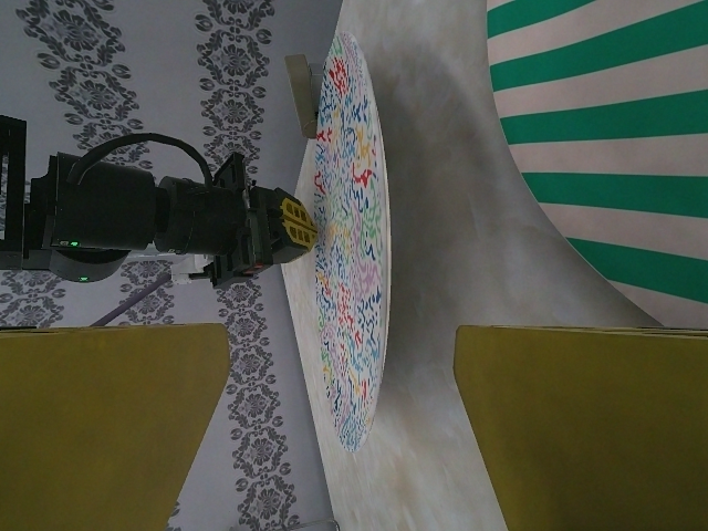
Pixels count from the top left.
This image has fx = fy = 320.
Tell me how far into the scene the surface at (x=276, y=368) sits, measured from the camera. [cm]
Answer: 48.9
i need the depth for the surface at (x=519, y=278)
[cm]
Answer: 12.7
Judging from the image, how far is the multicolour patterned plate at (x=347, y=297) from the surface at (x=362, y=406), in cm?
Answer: 6.9
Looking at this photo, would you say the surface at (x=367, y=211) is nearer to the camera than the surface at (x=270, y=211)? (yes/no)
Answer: Yes
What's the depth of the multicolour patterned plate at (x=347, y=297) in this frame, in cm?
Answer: 21.0
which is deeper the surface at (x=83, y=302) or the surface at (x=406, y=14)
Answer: surface at (x=83, y=302)
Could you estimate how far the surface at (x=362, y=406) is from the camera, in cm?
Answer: 16.9
